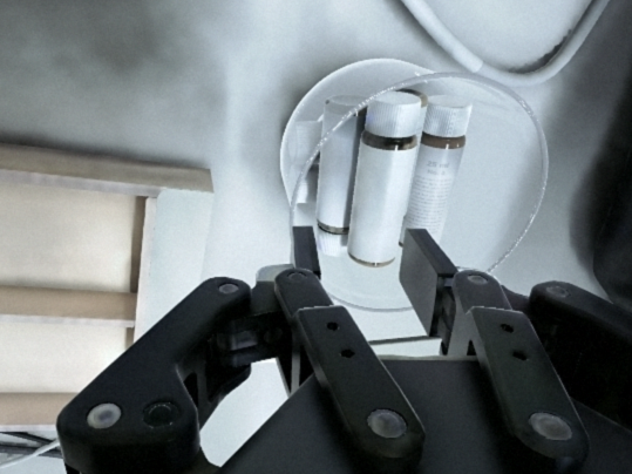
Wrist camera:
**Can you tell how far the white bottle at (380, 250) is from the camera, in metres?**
The depth is 0.222 metres.

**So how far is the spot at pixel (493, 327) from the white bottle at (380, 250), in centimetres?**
My estimate is 12.1 centimetres.

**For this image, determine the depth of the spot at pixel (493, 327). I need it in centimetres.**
It's about 10.2 centimetres away.

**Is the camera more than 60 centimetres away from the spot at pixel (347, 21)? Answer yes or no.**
No

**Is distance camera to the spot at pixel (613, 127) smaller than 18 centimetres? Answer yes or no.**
No

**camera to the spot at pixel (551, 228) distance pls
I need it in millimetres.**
Looks like 336 millimetres.

